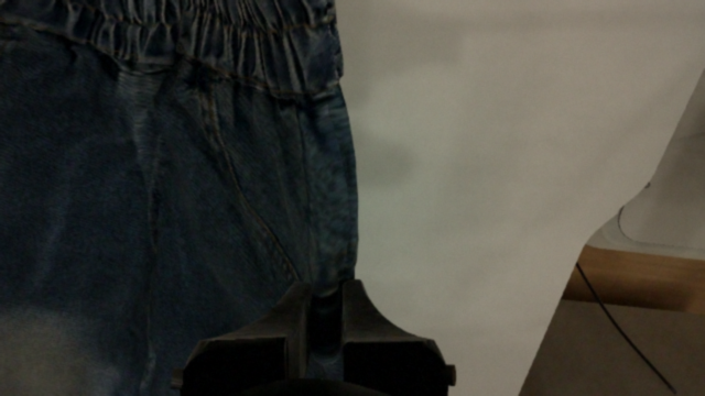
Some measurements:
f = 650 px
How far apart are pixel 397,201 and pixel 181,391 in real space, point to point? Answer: 24.8 cm
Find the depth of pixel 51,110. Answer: 31.7 cm
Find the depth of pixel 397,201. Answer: 38.3 cm
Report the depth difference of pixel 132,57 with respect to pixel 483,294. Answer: -13.9 cm
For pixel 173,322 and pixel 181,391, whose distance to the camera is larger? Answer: Pixel 173,322
